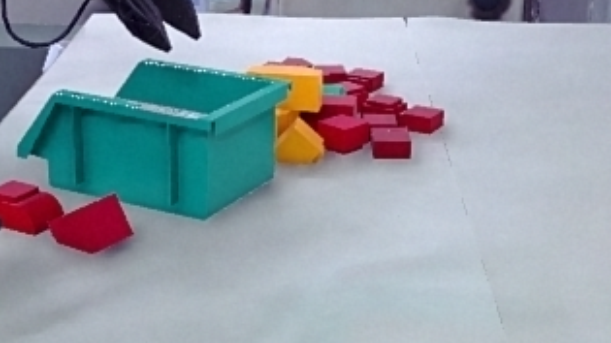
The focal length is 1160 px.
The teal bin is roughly 179 mm across.
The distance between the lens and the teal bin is 821 mm.
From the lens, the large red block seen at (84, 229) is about 769 mm away.
